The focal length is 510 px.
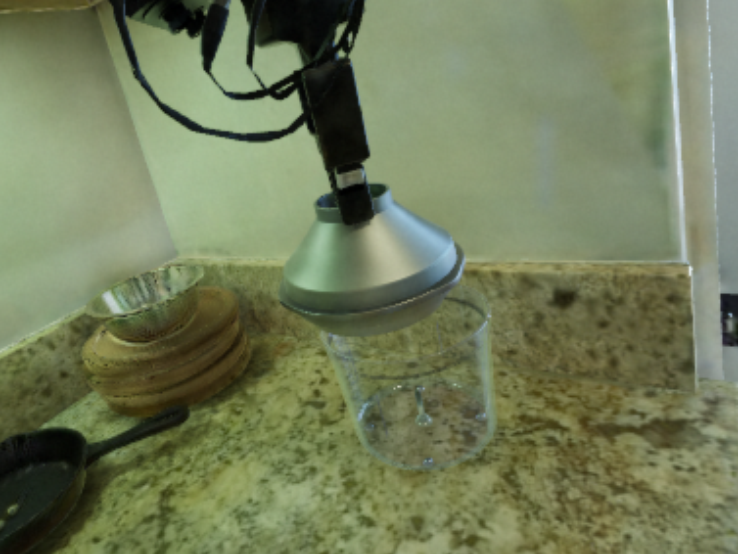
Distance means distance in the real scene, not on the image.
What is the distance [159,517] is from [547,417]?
0.33m

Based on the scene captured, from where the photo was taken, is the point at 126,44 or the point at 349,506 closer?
the point at 126,44

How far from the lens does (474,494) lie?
0.40 metres

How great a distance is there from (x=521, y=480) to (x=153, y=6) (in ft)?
1.28

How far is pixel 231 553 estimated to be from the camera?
0.38 meters

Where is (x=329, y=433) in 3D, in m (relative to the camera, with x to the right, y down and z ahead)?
(-0.041, 0.141, 0.479)

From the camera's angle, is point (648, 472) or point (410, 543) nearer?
point (410, 543)

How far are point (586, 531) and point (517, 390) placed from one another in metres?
0.15

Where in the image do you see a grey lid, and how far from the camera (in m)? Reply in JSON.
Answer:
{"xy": [423, 267], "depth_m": 0.337}

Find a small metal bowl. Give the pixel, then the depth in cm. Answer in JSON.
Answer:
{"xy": [138, 318], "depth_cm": 50.2}

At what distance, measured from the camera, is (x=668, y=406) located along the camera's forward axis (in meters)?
0.45

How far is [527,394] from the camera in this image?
48.8 cm

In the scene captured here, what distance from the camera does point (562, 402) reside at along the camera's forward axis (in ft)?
1.55

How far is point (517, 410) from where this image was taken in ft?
1.55

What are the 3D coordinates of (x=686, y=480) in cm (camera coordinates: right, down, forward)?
(19.7, 12.8, 38.5)

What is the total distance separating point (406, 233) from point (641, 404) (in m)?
0.25

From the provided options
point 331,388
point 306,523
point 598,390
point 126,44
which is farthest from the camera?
point 331,388

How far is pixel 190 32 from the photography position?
1.068 ft

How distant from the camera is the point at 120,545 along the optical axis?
1.290 feet

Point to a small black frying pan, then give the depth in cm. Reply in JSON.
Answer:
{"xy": [46, 480], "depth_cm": 46.9}
